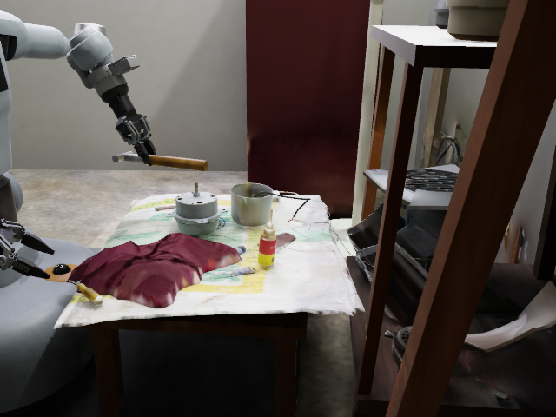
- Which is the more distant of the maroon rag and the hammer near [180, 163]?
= hammer
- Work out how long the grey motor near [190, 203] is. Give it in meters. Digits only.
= 0.10
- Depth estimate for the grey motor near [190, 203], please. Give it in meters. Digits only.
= 1.37
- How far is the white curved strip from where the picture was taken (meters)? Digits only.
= 1.20
